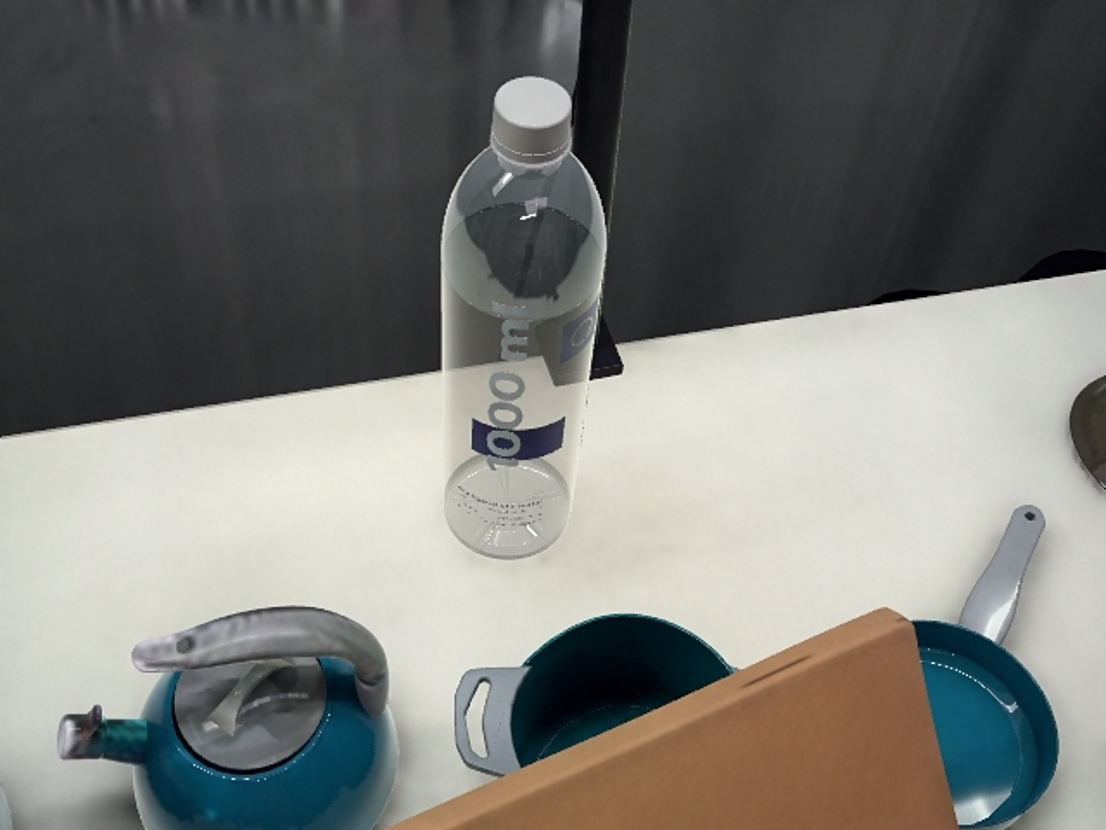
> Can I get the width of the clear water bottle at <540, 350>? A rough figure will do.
7 cm
